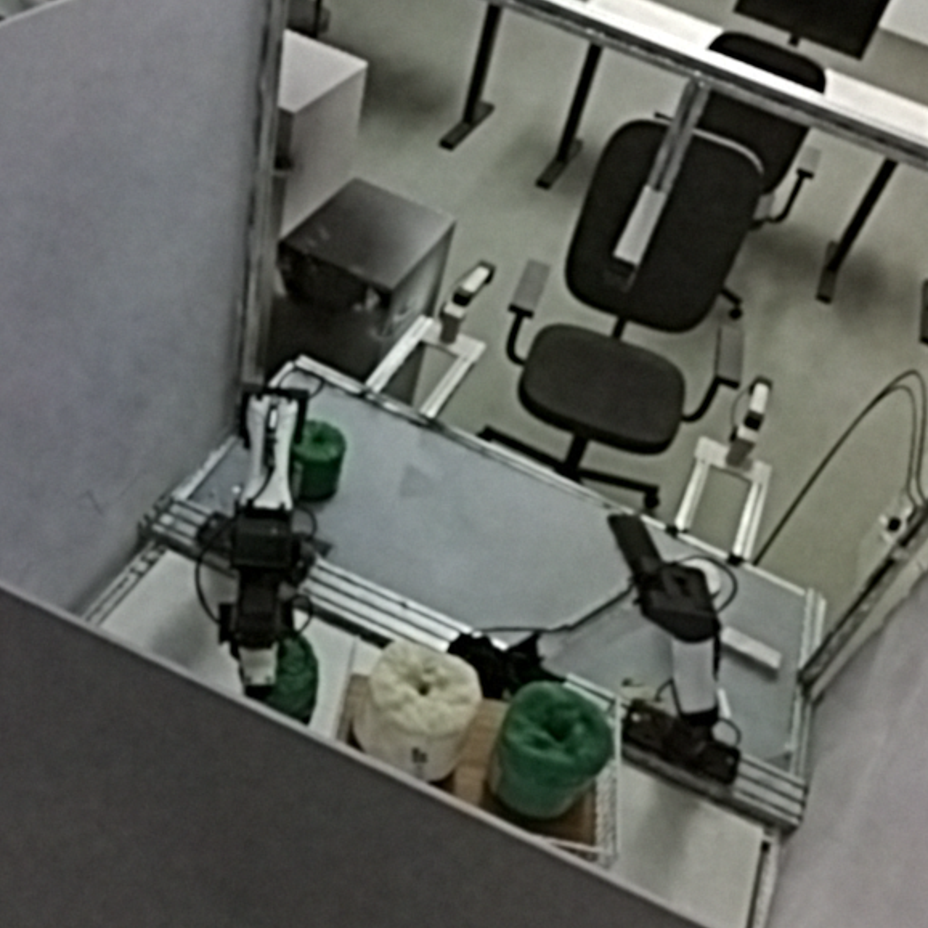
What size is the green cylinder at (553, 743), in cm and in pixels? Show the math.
Real span: about 15.3 cm
Edges: (517, 817), (579, 692)
Span in pixels = sqrt((579 - 517)^2 + (817 - 692)^2) = 140 px
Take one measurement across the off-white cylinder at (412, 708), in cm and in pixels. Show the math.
Real span: about 11.9 cm
Edges: (364, 689), (470, 733)
Span in pixels = sqrt((470 - 364)^2 + (733 - 689)^2) = 115 px
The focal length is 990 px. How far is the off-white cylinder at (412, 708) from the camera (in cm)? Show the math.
Depth = focal length * real span / span in pixels = 990 * 11.9 / 115 = 102.4 cm
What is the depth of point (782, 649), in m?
1.90
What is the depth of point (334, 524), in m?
1.85
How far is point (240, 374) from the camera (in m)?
1.84
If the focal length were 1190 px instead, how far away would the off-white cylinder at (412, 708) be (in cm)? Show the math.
Depth = focal length * real span / span in pixels = 1190 * 11.9 / 115 = 123.1 cm
